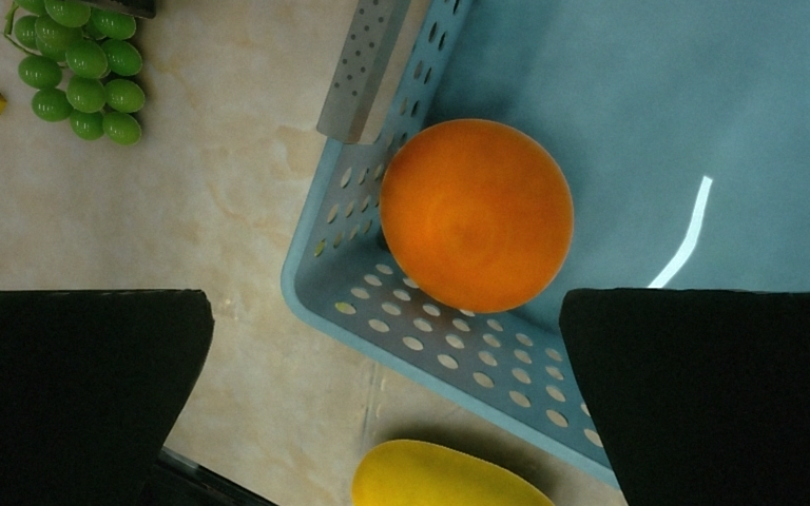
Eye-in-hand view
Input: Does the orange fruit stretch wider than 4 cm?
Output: Yep
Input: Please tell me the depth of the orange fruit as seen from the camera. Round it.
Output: Approximately 17 cm
